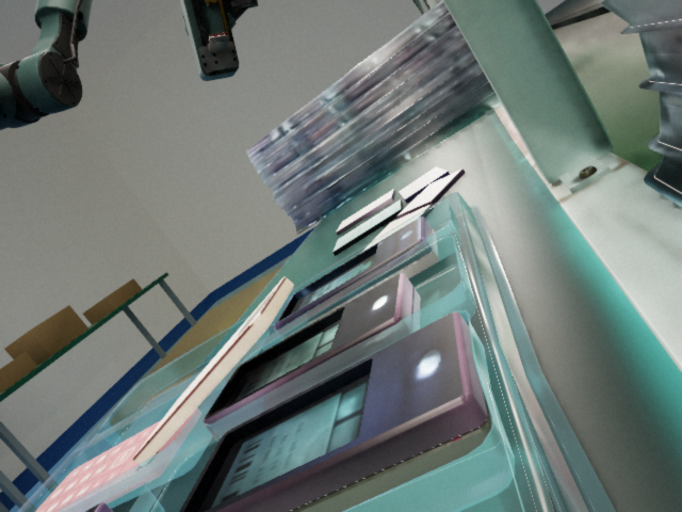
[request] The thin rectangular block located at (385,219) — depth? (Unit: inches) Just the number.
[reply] 18.5
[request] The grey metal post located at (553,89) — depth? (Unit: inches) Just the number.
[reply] 10.3
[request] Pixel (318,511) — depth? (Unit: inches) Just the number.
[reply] 5.6
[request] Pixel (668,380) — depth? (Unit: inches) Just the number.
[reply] 4.6
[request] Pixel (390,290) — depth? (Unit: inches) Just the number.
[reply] 9.1
